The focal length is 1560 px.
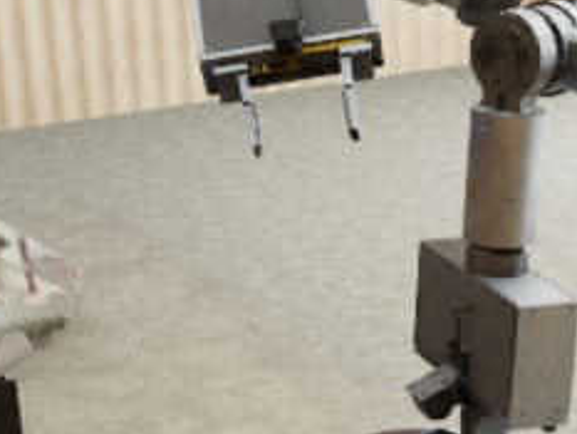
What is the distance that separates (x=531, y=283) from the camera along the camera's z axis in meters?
0.990

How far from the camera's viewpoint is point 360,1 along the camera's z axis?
4.302ft

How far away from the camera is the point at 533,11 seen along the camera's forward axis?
3.237ft

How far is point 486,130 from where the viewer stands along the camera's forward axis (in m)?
0.976

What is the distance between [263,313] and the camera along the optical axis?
280.0 centimetres

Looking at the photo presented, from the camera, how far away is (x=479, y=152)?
0.984 meters

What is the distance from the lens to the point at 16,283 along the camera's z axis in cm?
260.6

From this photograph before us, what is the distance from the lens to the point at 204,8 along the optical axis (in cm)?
132.8

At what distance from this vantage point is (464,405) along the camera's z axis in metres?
1.034
